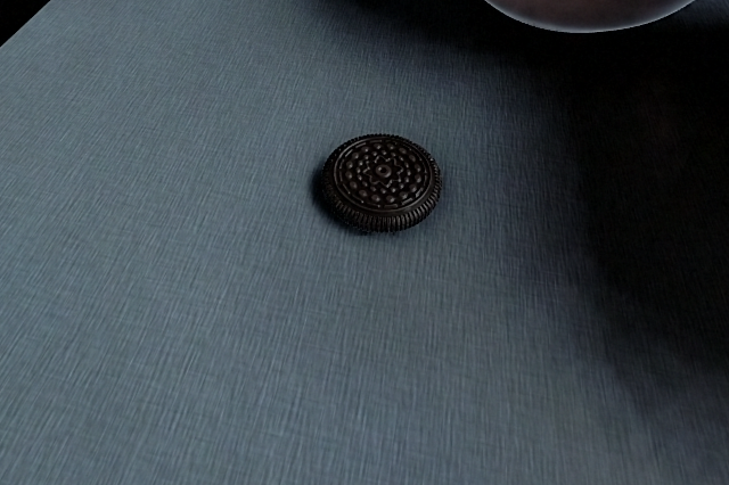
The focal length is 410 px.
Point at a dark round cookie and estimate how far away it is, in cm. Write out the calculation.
Position in the image: (376, 177)
Endpoints: (321, 183), (441, 183)
Apparent size = 441 - 321 = 120 px
True size ≈ 4.3 cm
Depth = focal length * true size / apparent size = 410 * 4.3 / 120 = 14.7 cm
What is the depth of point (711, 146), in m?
0.17
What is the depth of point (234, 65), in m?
0.20
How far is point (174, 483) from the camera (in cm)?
10.4
